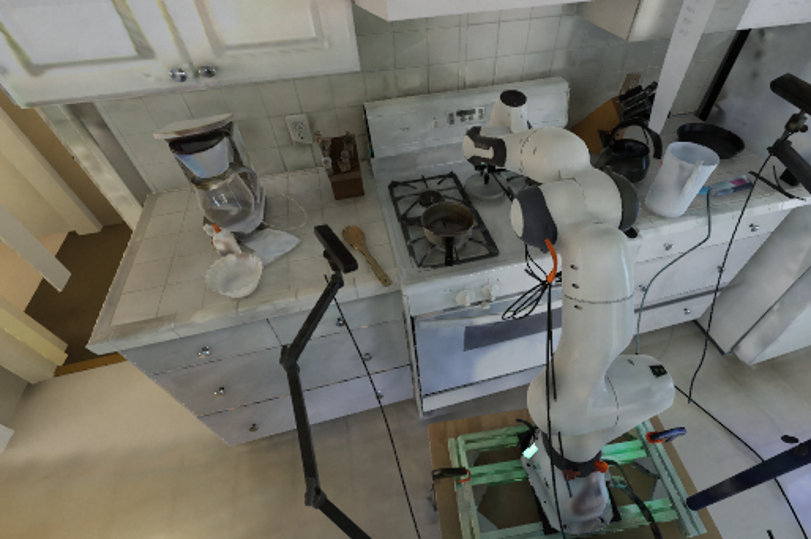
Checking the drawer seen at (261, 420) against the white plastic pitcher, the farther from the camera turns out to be the drawer.
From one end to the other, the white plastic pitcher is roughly 24 centimeters.
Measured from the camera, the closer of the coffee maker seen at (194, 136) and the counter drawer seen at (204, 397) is the coffee maker.
